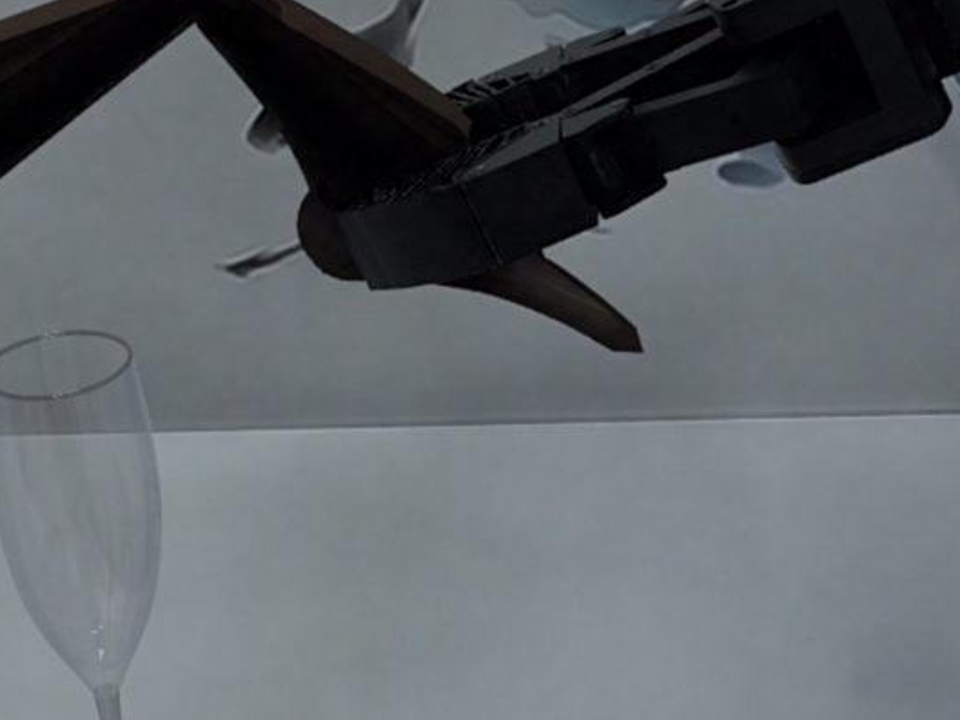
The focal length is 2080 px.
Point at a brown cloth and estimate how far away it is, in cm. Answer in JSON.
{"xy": [91, 37], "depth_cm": 57.1}
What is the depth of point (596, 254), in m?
1.090
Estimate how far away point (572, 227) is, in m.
0.555
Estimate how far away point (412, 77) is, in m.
0.582
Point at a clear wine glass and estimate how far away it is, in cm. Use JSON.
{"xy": [84, 418], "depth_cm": 72.3}
